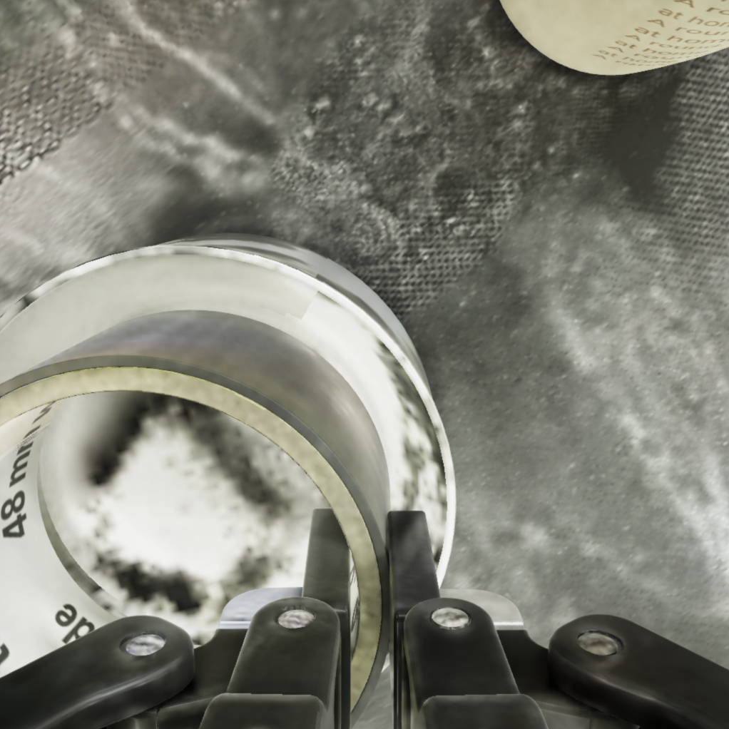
Is it the case that the spot at (563, 632) lies farther from the camera than the spot at (207, 489)? (Y/N)
N

I'd like to know which is nearer the camera: the spot at (598, 406) or the spot at (120, 439).
spot at (120, 439)

Could you estimate how far the spot at (136, 160) is from the camera? In m, please. Number only.
0.219

Could you estimate how far the spot at (689, 419) is from the camera? In m, please. Number only.
0.235

distance the spot at (207, 489) and the spot at (598, 406)
In m, please. Number only.
0.117

